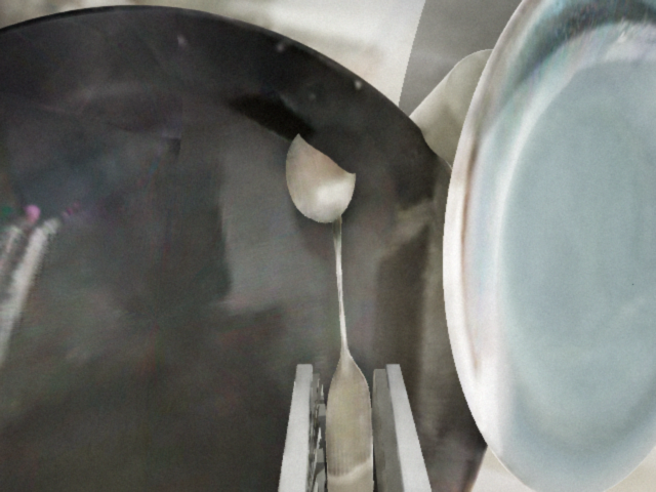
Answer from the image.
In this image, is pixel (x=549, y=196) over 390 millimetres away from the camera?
No.
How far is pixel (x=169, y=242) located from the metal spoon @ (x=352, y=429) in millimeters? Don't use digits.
One hundred four millimetres.
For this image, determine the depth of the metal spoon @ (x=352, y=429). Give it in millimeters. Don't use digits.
One hundred seventy-eight millimetres.
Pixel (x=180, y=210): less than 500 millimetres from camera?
Yes.
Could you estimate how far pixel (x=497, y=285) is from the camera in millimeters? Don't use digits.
One hundred thirty-seven millimetres.
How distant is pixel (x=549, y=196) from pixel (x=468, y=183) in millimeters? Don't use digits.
Sixty-four millimetres.
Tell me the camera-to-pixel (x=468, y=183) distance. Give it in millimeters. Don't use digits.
One hundred twenty millimetres.
